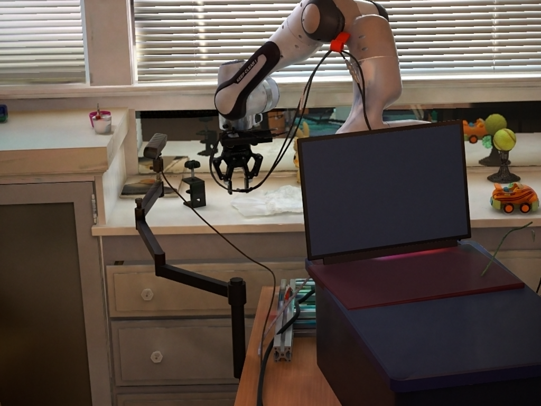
**What's the camera's distance to the thick cable at (261, 375)? Round it.**
259 cm

**In three-dimensional space, how far apart are the drawer at (150, 345) and the white wrinkled sheet at (267, 206)? Round it.**
49 cm

**Depth estimate for the white wrinkled sheet at (267, 206), please. Round it.**
347 cm

**I want to know how far the tennis ball at (501, 137) is from the camera. Round it.**
360 cm

**The dark candle holder at (502, 179) — depth? Round it.**
362 cm

**What's farther from the viewpoint: the drawer at (150, 345) or point (486, 264)?**
the drawer at (150, 345)

